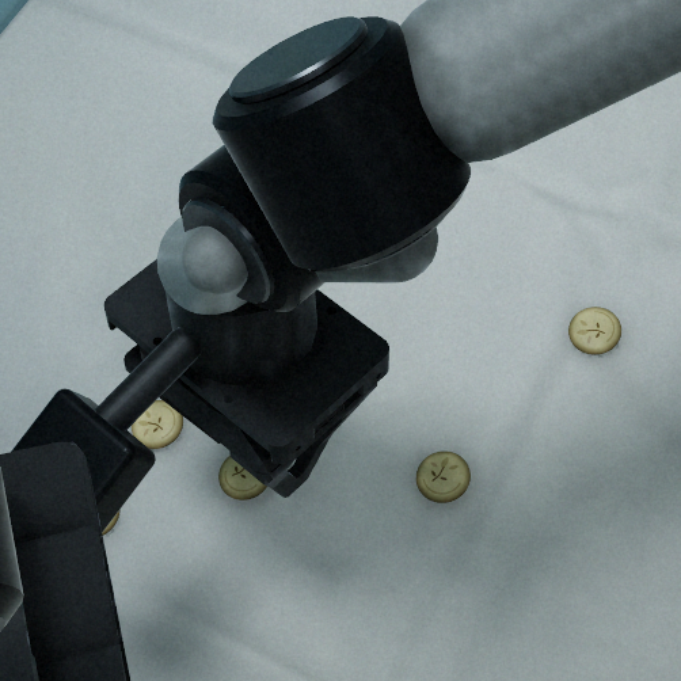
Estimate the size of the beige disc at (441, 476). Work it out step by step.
Real size ≈ 2.5 cm
Edge pixels: (416, 476), (470, 476)
Size in the image = 470 - 416 = 54 px
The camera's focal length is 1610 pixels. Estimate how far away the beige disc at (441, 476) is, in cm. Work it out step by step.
Depth = focal length × real size / size in the image = 1610 × 2.5 / 54 = 74.5 cm
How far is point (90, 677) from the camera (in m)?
0.330
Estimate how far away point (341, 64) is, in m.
0.466
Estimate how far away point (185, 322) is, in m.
0.599
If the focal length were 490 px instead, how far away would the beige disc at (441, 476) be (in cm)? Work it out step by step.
Depth = focal length × real size / size in the image = 490 × 2.5 / 54 = 22.7 cm
